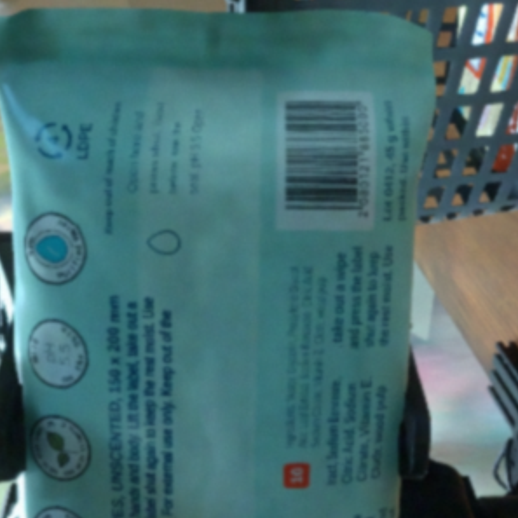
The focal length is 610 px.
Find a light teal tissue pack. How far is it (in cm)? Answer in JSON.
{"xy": [173, 145], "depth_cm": 10.4}
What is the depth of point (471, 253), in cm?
71.5
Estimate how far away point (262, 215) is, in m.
0.102
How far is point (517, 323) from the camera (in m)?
0.605
